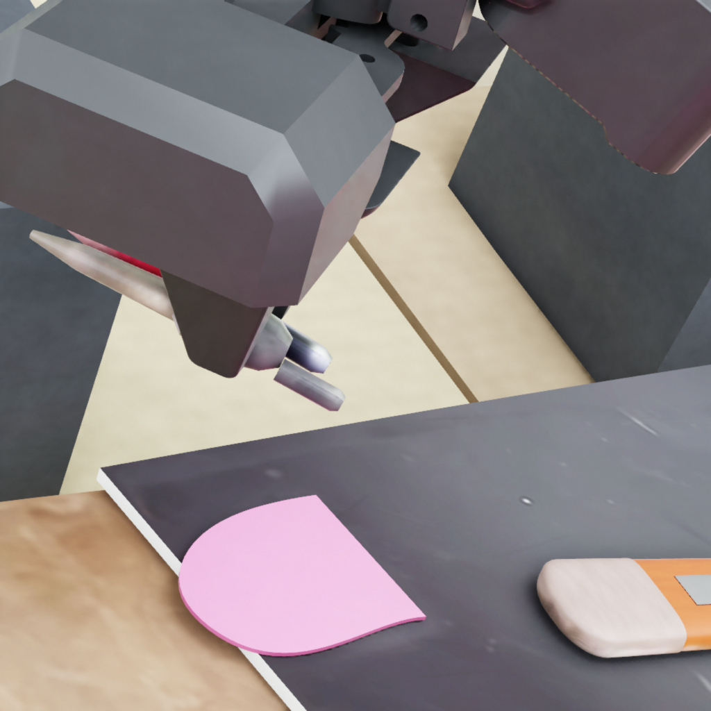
Query: Tell me how far into the scene the utility knife seen at (596, 603) sits, measured from the camera. Report lengths in cm. Number only.
Result: 40.9
Query: Tell me how far into the scene the small pink scrap seen at (309, 578) sits, measured from the camera. Report lengths in cm. Number only.
Result: 39.8
Query: Tell me how far into the scene the surface at (13, 427) sits, measured from the camera. Report lengths in cm. Number only.
Result: 55.1
Query: Tell me how far into the scene the surface at (467, 466) sits, measured from the camera. Report lengths in cm. Number only.
Result: 45.7
Query: Tell me how far into the scene the surface at (277, 295) sits, measured from the camera. Report lengths in cm. Number only.
Result: 29.3
Query: Tell me how far into the scene the surface at (287, 37) sits, measured from the camera. Report lengths in cm. Number only.
Result: 30.8
Query: What distance is the surface at (219, 257) from the camera at? Report lengths in cm. Number only.
Result: 29.0
Query: depth check: the surface at (707, 671) vs the surface at (476, 349), which is farther
Result: surface at (476, 349)
